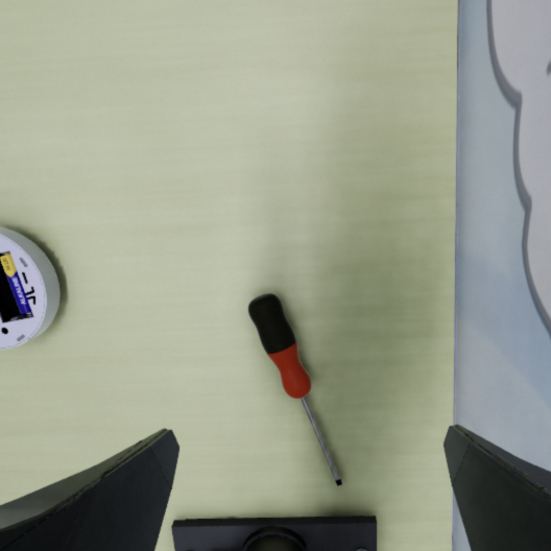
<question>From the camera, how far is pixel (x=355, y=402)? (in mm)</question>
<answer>426 mm</answer>
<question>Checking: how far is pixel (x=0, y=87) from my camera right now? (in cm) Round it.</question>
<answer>41 cm</answer>
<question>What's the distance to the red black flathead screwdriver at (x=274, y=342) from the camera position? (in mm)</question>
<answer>392 mm</answer>
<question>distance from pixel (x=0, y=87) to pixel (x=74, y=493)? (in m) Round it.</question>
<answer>0.41 m</answer>
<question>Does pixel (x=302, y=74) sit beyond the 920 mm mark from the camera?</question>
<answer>No</answer>
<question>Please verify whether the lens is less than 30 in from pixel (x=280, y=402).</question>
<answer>Yes</answer>
